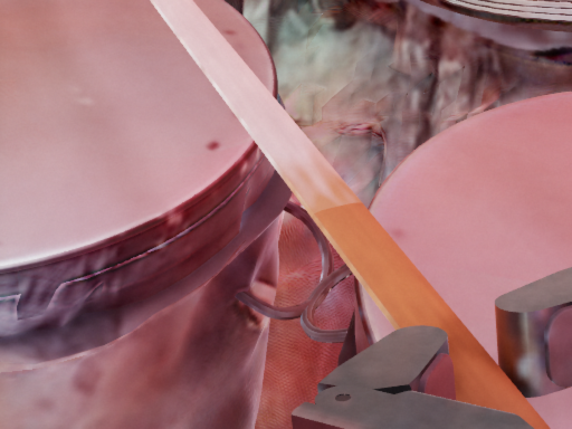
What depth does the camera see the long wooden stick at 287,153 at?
approximately 50.2 cm
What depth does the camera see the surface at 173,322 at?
approximately 62.3 cm
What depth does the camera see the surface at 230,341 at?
approximately 68.5 cm
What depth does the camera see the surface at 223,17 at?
approximately 74.4 cm
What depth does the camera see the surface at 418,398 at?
approximately 32.9 cm
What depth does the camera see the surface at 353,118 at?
approximately 109.1 cm
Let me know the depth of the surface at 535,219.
approximately 58.5 cm
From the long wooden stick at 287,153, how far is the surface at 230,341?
approximately 21.5 cm
